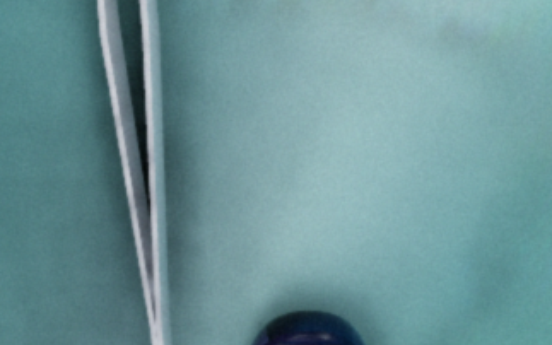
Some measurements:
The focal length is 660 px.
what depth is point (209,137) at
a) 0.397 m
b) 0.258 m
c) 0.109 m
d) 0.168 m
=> c) 0.109 m
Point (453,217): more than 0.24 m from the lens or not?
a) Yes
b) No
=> b) No
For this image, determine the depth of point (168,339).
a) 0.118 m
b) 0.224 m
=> a) 0.118 m
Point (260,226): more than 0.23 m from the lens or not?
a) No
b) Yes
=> a) No
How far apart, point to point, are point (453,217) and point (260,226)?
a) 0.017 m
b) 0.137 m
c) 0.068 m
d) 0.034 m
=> d) 0.034 m
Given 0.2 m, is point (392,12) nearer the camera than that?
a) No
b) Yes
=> b) Yes
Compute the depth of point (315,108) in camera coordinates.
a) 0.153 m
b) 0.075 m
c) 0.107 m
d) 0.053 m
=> c) 0.107 m
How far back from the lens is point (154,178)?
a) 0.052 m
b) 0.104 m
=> b) 0.104 m
